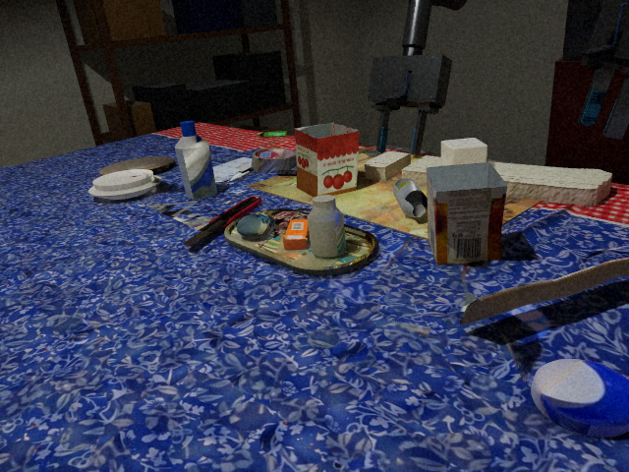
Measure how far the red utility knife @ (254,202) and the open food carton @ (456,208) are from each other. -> roughly 38.4 cm
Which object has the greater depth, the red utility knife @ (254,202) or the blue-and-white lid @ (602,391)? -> the red utility knife
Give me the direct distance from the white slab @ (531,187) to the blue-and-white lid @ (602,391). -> roughly 43.0 cm
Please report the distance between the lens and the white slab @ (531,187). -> roughly 72.6 cm
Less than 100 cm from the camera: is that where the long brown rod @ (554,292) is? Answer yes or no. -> yes
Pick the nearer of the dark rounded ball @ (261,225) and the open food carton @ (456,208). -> the open food carton
